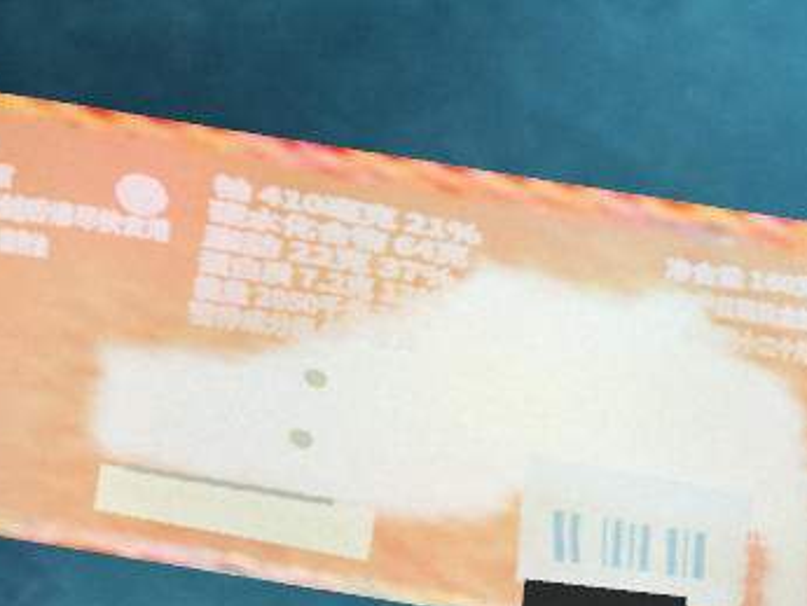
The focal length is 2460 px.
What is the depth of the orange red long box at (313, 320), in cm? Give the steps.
Physical size: about 8.9 cm
Edges: (272, 579), (341, 147)
Size in the image = sqrt((341 - 272)^2 + (579 - 147)^2) = 437 px
Depth = focal length * physical size / size in the image = 2460 * 8.9 / 437 = 50.1 cm
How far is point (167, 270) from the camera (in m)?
0.51
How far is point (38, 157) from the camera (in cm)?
51.5
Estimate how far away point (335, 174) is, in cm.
51.6
